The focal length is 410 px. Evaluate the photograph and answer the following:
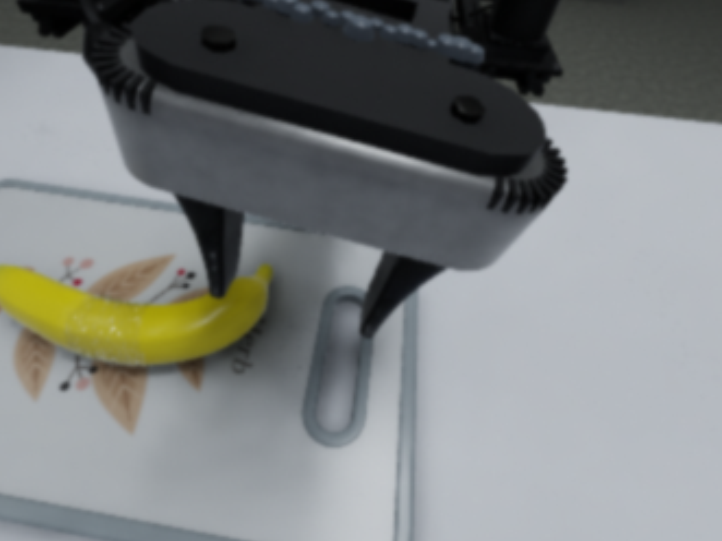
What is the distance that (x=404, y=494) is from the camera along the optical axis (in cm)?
22.9

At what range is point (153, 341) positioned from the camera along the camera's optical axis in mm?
225

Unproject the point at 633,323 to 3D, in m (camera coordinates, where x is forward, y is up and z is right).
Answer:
(0.331, -0.038, 0.203)

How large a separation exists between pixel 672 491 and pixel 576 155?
1.072 ft

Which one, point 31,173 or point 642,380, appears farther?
point 31,173

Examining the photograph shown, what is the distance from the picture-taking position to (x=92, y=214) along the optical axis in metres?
0.318

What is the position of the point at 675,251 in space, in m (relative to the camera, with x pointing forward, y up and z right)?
(0.384, 0.019, 0.273)

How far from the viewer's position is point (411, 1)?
93 millimetres

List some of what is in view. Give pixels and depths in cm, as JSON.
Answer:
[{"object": "yellow banana", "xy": [81, 310], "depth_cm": 22.5}]

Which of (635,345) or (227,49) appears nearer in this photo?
(227,49)

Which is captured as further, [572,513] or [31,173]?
[31,173]

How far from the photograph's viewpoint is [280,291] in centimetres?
29.7

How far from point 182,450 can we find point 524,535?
0.192m

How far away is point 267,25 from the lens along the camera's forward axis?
7.4 cm

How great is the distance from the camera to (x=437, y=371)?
0.939ft

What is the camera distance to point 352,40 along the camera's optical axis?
7.8 centimetres

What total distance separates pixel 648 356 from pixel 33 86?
0.654 meters

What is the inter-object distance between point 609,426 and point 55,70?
0.652m
